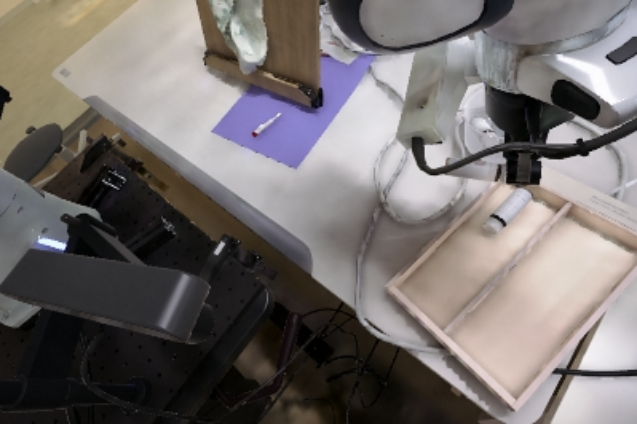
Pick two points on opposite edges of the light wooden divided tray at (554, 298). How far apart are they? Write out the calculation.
True size ≈ 28.2 cm
Opposite edges: (449, 350), (593, 188)
Size in pixels = √((593 − 449)² + (350 − 188)²) = 217 px
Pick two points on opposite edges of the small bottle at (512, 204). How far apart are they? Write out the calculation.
True size ≈ 8.1 cm
Opposite edges: (486, 231), (528, 189)
Size in pixels = √((528 − 486)² + (231 − 189)²) = 59 px
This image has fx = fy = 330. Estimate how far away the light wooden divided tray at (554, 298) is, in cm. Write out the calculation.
Depth = focal length × true size / size in pixels = 330 × 28.2 / 217 = 42.9 cm
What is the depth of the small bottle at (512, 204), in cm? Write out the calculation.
Depth = focal length × true size / size in pixels = 330 × 8.1 / 59 = 45.3 cm
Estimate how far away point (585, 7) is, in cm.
19.1
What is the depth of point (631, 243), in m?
0.399
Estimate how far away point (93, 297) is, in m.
0.216
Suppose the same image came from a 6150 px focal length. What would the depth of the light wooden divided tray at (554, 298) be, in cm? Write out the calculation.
Depth = focal length × true size / size in pixels = 6150 × 28.2 / 217 = 799.2 cm
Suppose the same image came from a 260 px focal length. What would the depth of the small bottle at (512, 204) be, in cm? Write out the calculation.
Depth = focal length × true size / size in pixels = 260 × 8.1 / 59 = 35.7 cm
